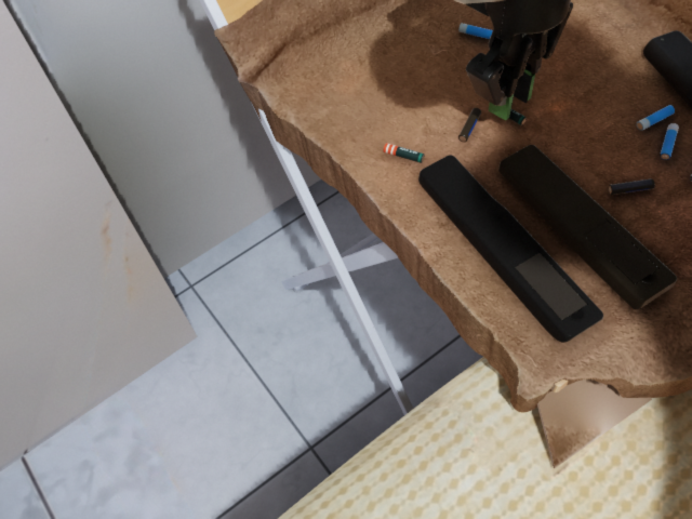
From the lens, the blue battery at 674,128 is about 29.2 inches away.
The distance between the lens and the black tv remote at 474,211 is 27.3 inches.
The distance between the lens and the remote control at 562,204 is 27.2 inches.
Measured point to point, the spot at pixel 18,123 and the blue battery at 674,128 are 31.3 inches apart.
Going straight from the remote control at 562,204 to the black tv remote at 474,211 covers 3.4 inches.
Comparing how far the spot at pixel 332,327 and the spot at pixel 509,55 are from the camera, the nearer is the spot at pixel 509,55.
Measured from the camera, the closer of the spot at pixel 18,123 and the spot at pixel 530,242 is the spot at pixel 530,242.
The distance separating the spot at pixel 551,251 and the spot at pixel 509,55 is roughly 7.4 inches.
